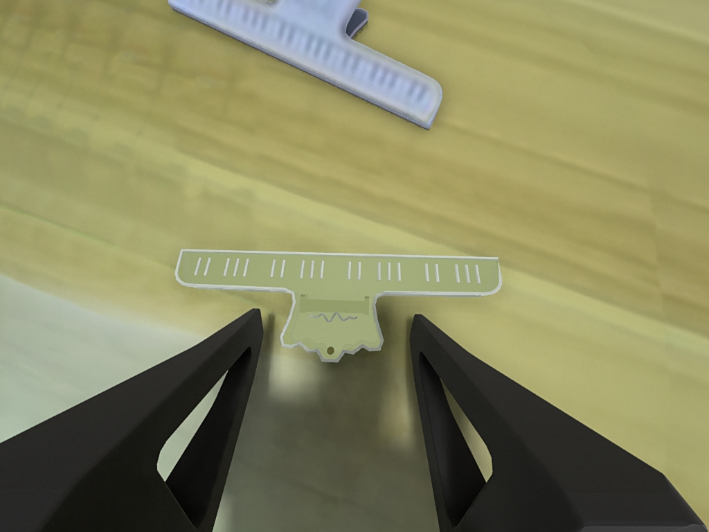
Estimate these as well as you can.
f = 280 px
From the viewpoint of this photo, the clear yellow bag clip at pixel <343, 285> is 122 millimeters away.
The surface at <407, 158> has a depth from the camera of 135 millimeters.
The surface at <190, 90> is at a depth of 141 millimeters.
